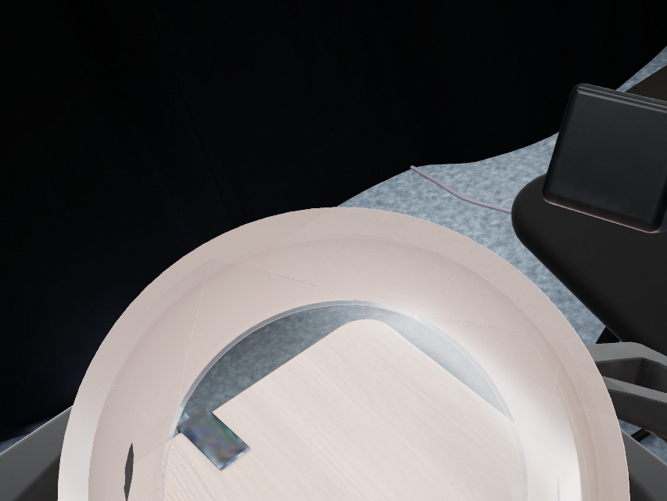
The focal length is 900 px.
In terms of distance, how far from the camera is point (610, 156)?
29.5 centimetres

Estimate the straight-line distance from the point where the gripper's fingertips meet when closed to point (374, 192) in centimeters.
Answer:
159.4

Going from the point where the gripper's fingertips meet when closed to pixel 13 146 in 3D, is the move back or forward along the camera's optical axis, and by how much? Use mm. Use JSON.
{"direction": "forward", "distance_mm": 1054}

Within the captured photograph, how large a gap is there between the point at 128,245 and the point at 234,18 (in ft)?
1.32

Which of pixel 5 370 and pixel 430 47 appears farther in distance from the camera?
pixel 430 47

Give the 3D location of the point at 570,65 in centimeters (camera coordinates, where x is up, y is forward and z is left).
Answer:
(34.5, 166.9, -44.2)

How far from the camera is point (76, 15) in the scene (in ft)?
3.92

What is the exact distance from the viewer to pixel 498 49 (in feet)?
5.25

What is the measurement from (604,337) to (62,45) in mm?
753

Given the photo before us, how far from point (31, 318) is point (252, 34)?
0.56 meters

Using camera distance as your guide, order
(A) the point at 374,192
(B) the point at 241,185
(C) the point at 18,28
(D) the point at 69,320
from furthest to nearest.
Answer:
(A) the point at 374,192
(B) the point at 241,185
(D) the point at 69,320
(C) the point at 18,28

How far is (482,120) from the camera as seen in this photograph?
166.5cm

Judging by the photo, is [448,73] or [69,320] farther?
[448,73]

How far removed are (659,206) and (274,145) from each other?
4.250 feet

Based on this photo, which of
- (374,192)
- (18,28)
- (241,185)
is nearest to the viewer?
(18,28)

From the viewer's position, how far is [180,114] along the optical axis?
4.109 ft

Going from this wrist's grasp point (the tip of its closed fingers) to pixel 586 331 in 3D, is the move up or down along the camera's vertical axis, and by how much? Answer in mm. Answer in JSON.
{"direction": "down", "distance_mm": 94}

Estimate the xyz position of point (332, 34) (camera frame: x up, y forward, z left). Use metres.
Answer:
(0.371, 1.539, 0.001)

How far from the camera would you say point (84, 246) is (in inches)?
50.16

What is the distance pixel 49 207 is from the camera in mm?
1227

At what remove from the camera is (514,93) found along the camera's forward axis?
5.392ft

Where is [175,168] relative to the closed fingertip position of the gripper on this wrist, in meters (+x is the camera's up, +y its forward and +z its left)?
(0.144, 1.195, 0.233)

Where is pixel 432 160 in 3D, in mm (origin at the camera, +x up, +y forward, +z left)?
(172, 1722, -191)

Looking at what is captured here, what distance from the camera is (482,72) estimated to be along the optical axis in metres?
1.62

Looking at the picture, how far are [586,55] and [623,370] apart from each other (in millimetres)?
1577

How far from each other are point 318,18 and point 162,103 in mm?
401

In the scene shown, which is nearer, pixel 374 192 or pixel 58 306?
pixel 58 306
